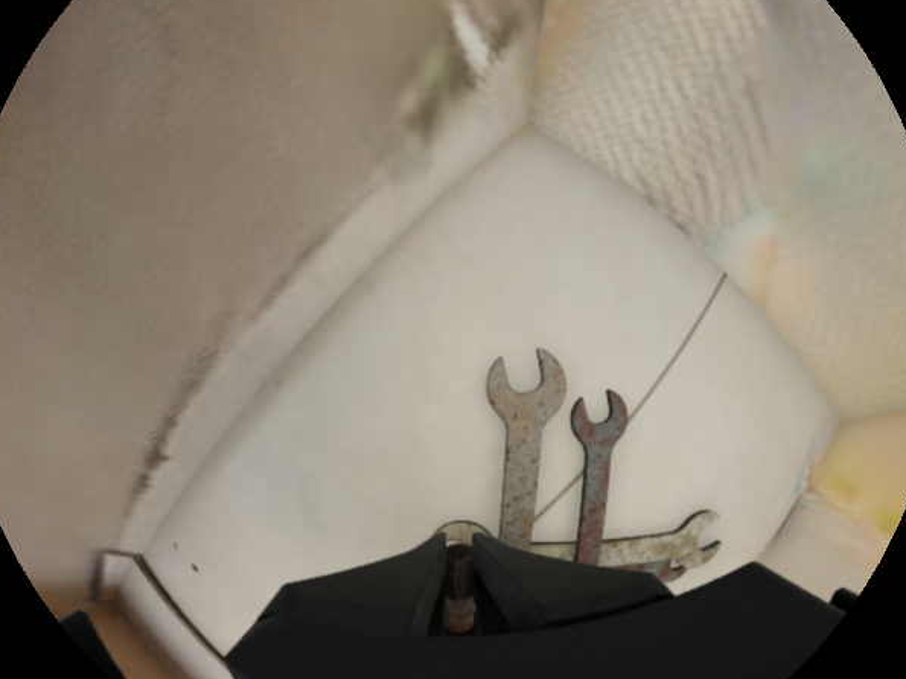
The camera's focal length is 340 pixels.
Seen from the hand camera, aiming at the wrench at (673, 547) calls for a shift down.
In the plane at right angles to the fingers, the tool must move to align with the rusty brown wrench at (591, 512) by 51 mm right and 4 mm up.
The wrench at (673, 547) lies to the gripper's right.
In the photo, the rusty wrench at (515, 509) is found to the right of the gripper.
